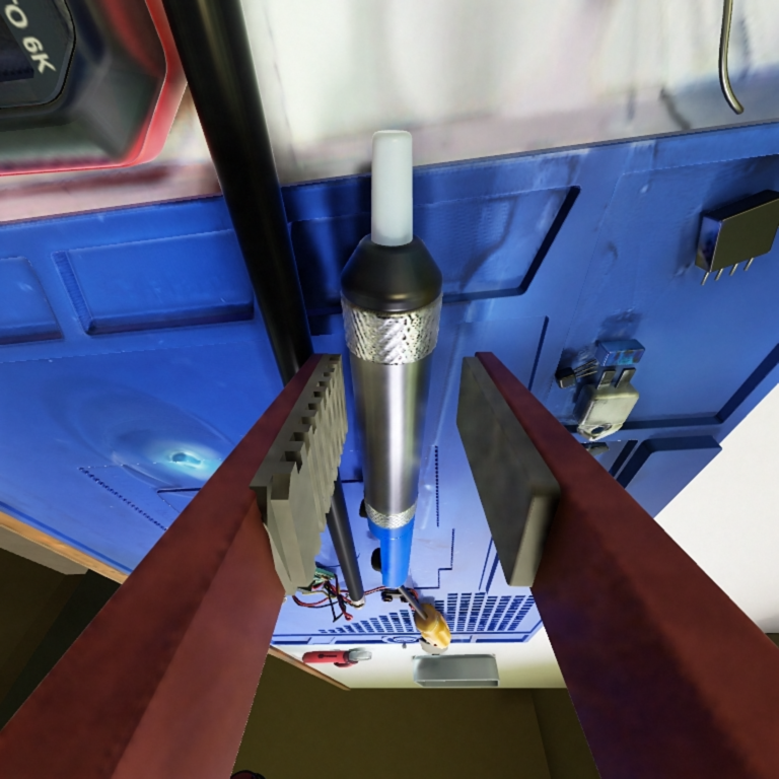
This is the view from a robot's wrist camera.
pixel (461, 557) depth along approach from the fingertips (cm): 5
pixel (716, 397) ahead of fingertips along the gripper's axis (cm): 2
depth reading for pixel (434, 206) (cm): 6
L/R of pixel (716, 397) w.r.t. gripper: right
pixel (461, 557) lateral side vs the fingertips: right
